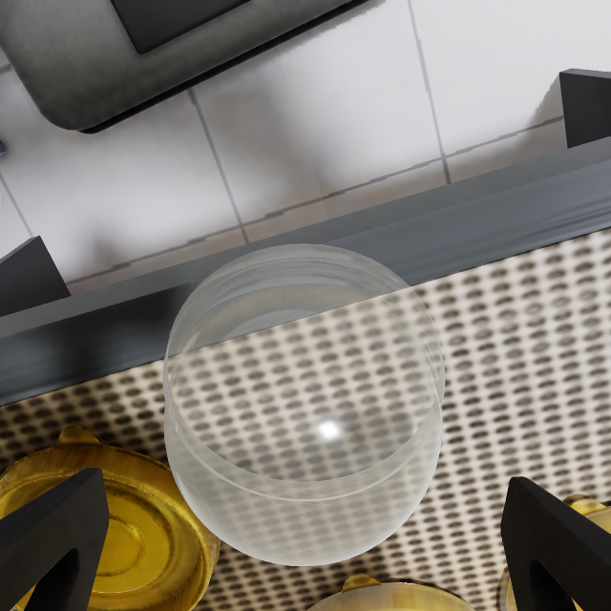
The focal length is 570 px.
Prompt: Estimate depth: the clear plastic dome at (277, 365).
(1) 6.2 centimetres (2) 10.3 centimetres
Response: 2

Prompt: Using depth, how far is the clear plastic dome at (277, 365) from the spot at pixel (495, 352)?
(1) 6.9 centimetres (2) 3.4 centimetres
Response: 1

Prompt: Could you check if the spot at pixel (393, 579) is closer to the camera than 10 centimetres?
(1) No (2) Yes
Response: 1

